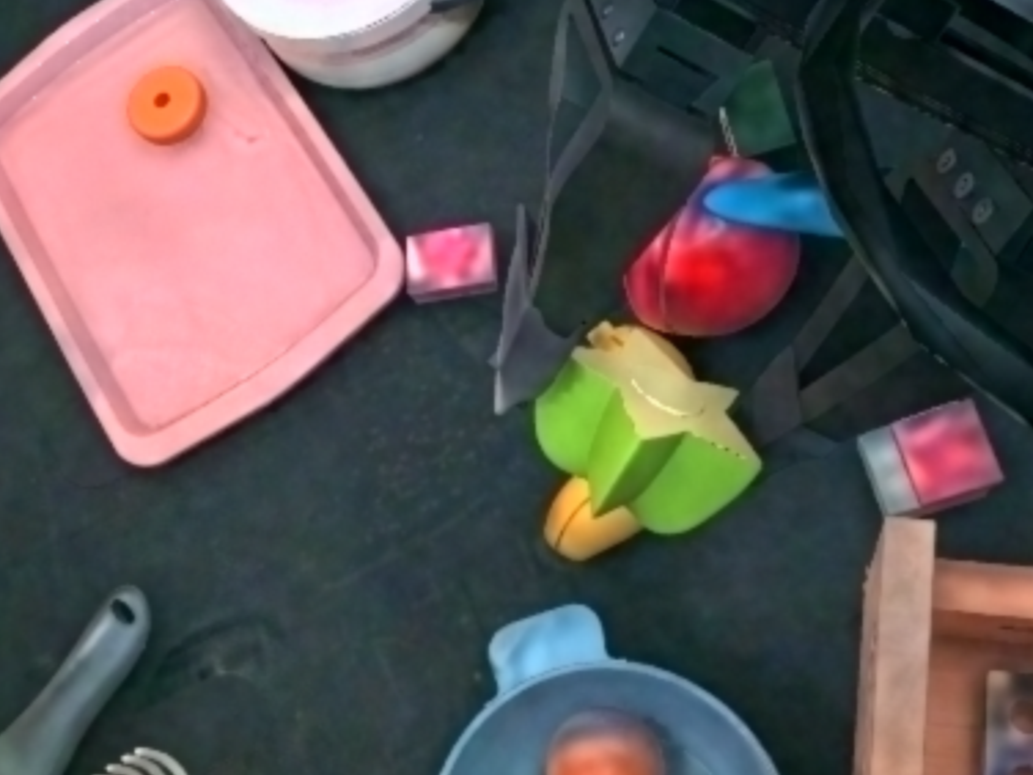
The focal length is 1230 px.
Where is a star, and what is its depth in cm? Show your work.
Position in the image: (699, 454)
Opposite edges: (587, 349), (709, 516)
Apparent span = √((709 − 587)² + (516 − 349)²) = 207 px
True span ≈ 4.4 cm
Depth = focal length × true span ÷ apparent span = 1230 × 4.4 ÷ 207 = 26.1 cm
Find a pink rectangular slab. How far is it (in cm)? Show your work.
Position in the image: (276, 267)
Opposite edges: (36, 298), (313, 118)
Apparent span = √((313 − 36)² + (298 − 118)²) = 330 px
True span ≈ 14.9 cm
Depth = focal length × true span ÷ apparent span = 1230 × 14.9 ÷ 330 = 55.5 cm
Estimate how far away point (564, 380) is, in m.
0.26
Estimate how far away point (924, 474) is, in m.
0.42
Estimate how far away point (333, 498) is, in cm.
50.2
